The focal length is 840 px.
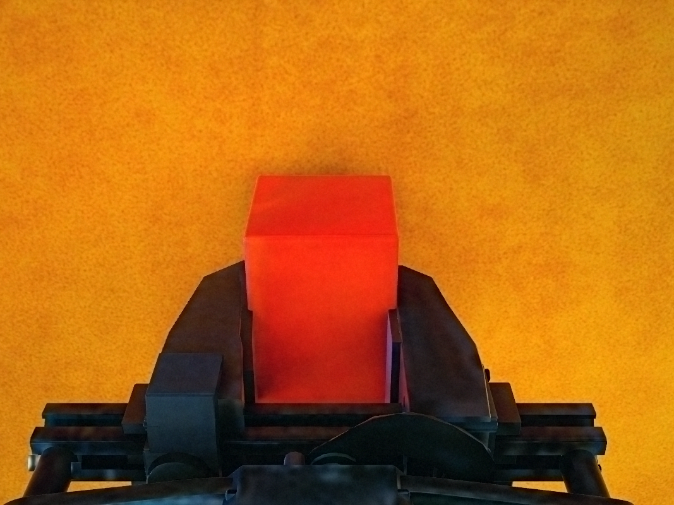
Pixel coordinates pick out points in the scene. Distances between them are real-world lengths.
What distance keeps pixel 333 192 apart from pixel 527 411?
0.191 ft

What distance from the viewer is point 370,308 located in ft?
0.533

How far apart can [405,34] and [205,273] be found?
76 millimetres

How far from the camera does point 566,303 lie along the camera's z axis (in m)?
0.213

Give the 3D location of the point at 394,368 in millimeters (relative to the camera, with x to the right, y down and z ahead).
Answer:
(11, 21, 154)

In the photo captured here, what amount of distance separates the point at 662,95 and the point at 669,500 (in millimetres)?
124

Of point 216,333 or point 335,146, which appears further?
point 335,146

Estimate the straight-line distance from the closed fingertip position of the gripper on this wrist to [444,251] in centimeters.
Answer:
3.8

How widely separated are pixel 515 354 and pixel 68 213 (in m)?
0.118

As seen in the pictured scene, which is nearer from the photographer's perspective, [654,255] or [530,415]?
[530,415]

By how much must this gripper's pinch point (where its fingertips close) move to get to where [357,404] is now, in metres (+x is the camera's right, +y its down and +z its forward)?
(0.007, 0.014, -0.036)

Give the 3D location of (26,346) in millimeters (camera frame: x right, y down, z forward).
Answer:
(-81, 25, 218)

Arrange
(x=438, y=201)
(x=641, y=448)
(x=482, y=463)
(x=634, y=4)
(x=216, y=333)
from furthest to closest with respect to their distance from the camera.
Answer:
(x=641, y=448) > (x=438, y=201) > (x=634, y=4) > (x=216, y=333) > (x=482, y=463)

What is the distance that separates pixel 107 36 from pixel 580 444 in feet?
0.416

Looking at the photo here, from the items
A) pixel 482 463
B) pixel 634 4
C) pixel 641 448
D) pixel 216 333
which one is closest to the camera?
pixel 482 463

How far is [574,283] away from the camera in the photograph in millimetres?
211

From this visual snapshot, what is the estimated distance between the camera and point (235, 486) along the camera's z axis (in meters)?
0.125

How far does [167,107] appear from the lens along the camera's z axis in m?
0.189

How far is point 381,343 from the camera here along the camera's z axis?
0.166 meters

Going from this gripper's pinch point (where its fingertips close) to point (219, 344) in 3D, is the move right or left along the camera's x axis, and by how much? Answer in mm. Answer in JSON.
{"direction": "left", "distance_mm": 18}

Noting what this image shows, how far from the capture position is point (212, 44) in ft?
0.598

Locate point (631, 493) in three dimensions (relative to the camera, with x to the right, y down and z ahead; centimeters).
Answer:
(8.5, 7.0, 24.2)

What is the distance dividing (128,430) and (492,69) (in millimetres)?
108

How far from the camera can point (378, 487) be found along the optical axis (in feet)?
0.405

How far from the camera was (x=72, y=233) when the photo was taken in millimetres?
203

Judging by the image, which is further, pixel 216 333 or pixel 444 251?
pixel 444 251

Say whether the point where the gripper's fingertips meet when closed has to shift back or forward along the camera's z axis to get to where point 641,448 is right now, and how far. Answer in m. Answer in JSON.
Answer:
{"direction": "forward", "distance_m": 0.049}
